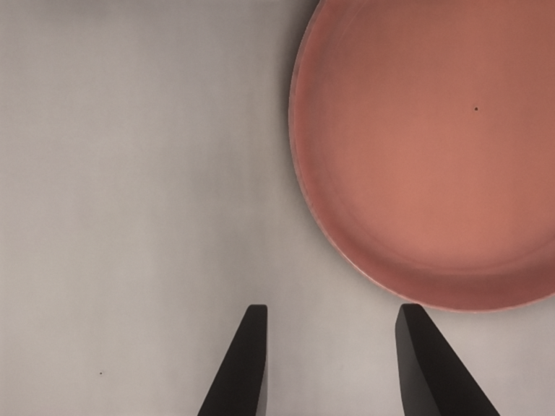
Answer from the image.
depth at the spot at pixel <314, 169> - 27.0 centimetres
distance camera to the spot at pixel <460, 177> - 28.5 centimetres
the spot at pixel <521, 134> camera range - 28.5 centimetres
